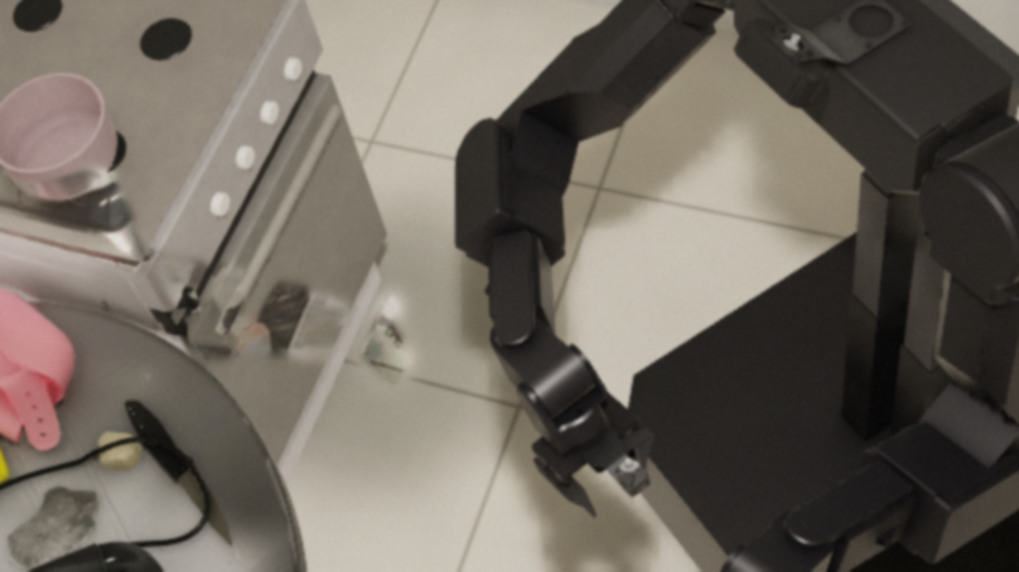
Can the hand, opened 0.6 feet, get around the pink saucepan?
yes
